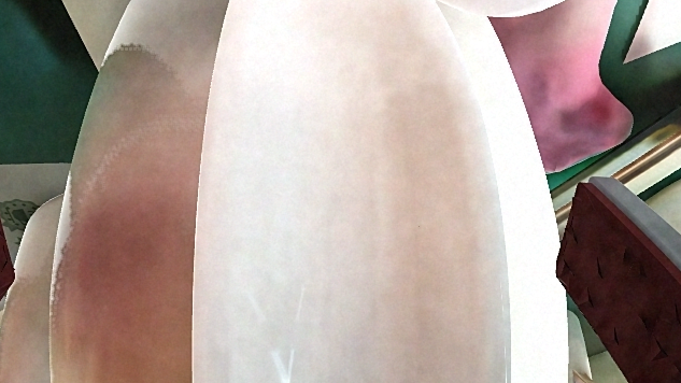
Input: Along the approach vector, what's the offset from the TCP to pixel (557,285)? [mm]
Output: ~21 mm.
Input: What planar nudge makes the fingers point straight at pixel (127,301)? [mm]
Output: 27 mm left / 17 mm down.
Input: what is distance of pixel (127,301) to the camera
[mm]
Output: ~90 mm.
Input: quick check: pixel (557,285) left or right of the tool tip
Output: Right.
